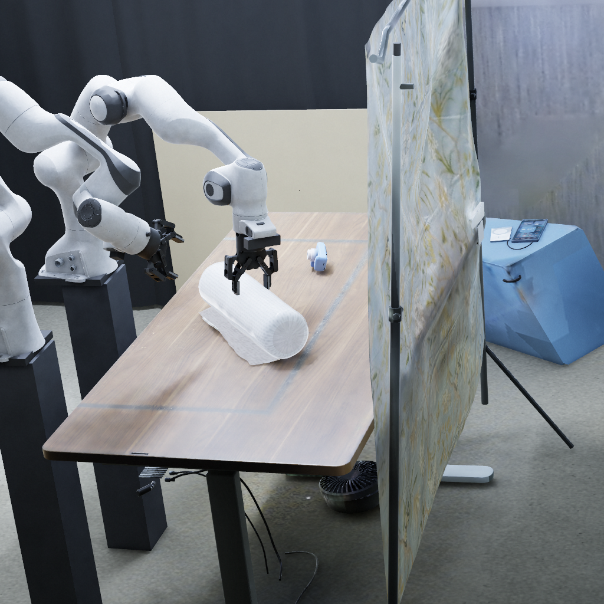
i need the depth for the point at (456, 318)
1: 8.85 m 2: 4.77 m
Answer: 2
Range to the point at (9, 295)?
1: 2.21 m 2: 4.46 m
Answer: 2
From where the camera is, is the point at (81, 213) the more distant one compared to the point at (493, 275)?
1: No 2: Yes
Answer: 1
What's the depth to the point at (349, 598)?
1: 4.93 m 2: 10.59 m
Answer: 1
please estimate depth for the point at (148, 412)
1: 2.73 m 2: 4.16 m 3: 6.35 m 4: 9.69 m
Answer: 2
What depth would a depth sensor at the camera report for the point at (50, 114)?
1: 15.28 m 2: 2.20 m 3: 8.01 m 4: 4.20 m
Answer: 4
